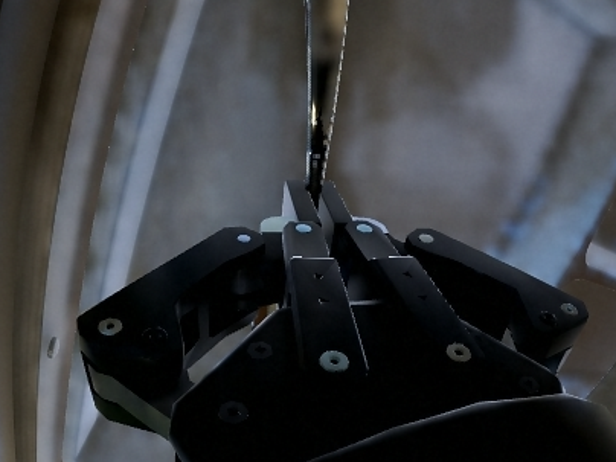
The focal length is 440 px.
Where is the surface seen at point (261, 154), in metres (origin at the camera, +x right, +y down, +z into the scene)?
(-0.021, -0.034, 0.196)

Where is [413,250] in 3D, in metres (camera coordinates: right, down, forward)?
(0.031, 0.006, 0.127)

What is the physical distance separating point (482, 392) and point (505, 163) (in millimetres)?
171

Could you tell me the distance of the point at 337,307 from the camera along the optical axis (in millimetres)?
91

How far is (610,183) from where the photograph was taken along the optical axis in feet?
0.612

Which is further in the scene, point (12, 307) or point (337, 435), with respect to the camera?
point (12, 307)

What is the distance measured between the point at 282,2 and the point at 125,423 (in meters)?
0.161

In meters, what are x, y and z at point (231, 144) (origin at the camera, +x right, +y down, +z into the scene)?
(-0.034, -0.038, 0.191)

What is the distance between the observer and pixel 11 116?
7.6cm

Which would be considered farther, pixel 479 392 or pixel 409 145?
pixel 409 145

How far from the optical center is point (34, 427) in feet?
0.476

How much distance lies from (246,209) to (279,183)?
0.020 m

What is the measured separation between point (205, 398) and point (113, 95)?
109 mm

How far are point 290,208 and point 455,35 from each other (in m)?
0.114

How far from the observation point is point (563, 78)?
0.667 ft

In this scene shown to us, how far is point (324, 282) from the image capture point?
9.8 centimetres

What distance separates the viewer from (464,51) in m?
0.188

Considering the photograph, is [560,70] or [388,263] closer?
[388,263]

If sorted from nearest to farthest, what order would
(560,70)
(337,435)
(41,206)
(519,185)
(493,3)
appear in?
(337,435), (41,206), (493,3), (560,70), (519,185)

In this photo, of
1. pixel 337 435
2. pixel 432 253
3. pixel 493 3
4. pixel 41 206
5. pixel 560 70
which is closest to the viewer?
pixel 337 435

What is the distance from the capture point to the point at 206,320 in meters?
0.110

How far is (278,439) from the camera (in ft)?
0.222

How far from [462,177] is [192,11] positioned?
0.505ft
